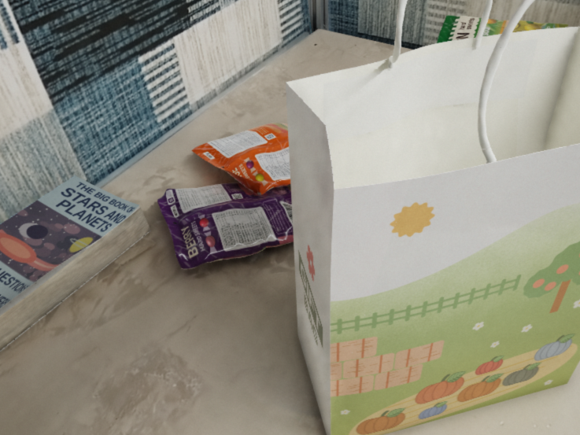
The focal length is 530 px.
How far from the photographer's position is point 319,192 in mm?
299

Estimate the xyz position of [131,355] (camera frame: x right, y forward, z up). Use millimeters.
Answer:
(-148, 490, -128)

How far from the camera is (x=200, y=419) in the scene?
44.1 centimetres

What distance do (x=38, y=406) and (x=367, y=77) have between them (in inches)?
15.31

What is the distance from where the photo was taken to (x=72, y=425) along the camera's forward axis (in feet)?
1.454

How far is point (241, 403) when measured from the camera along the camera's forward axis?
449 mm

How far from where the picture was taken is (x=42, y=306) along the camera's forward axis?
20.66 inches

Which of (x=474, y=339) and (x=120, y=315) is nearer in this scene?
(x=474, y=339)

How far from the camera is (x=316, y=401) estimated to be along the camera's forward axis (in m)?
0.447

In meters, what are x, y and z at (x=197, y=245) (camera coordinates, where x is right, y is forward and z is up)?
(-0.095, 0.544, -0.028)

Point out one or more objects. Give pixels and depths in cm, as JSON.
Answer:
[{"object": "paper bag", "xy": [496, 182], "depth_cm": 25.9}, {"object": "snack bag", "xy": [257, 154], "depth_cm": 64.7}, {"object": "book", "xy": [62, 233], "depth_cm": 57.2}]

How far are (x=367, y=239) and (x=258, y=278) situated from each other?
0.298 meters

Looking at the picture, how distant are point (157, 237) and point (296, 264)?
0.785ft

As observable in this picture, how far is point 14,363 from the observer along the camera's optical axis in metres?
0.490

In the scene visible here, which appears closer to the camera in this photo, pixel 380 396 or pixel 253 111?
pixel 380 396

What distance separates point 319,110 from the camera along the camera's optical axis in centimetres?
34.0

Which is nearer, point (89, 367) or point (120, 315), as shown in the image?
point (89, 367)

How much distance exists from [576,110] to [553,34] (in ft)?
0.184
